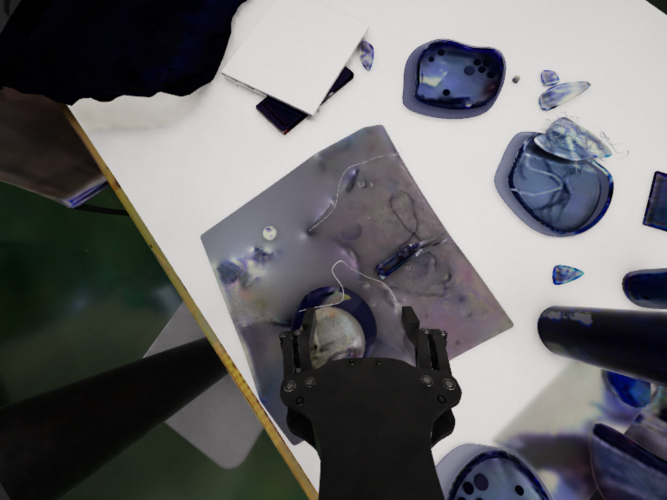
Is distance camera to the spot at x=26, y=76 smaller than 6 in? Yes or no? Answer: No
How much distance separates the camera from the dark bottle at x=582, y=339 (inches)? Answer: About 9.0 in
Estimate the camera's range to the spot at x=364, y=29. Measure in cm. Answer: About 36.9 cm
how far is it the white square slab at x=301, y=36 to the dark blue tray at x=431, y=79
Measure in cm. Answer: About 23.5 cm
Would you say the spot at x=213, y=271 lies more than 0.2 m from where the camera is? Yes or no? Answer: Yes
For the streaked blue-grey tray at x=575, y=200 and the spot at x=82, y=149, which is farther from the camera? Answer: The spot at x=82, y=149
